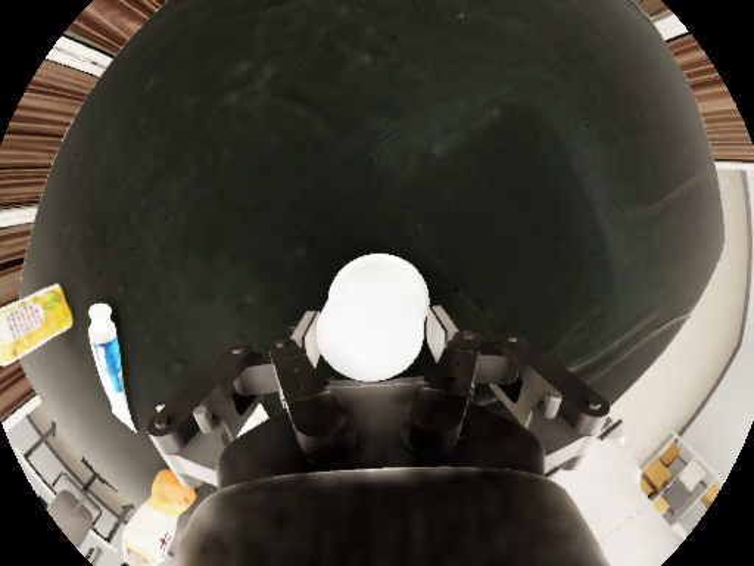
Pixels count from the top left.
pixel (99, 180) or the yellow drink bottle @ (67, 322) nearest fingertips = Pixel (99, 180)
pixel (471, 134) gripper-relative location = Right 7.2 centimetres, up 12.2 centimetres and forward 5.2 centimetres
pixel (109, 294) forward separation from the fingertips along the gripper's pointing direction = 5.1 centimetres
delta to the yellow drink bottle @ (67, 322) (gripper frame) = Left 39.0 centimetres, down 3.3 centimetres and forward 3.6 centimetres
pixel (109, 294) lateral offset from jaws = Left 28.0 centimetres
